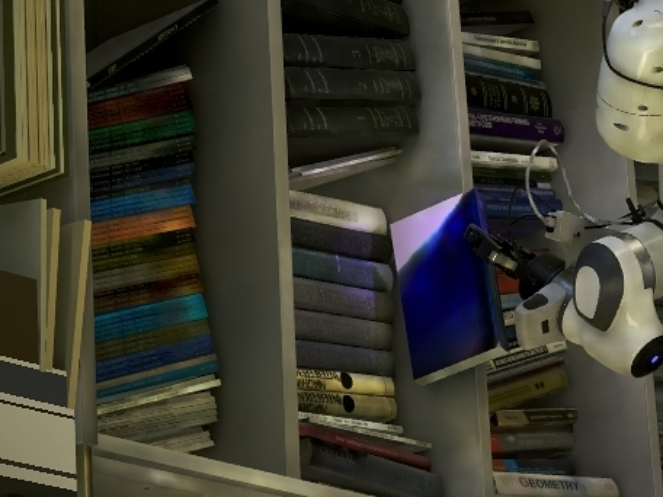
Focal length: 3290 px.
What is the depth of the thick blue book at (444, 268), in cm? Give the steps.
Physical size ≈ 23.1 cm
Edge pixels: (434, 205), (462, 370)
Size in the image = √((462 − 434)² + (370 − 205)²) = 167 px
Depth = focal length × physical size / size in the image = 3290 × 23.1 / 167 = 455.1 cm
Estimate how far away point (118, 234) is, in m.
4.066
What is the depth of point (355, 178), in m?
4.561
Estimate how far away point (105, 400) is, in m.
4.060
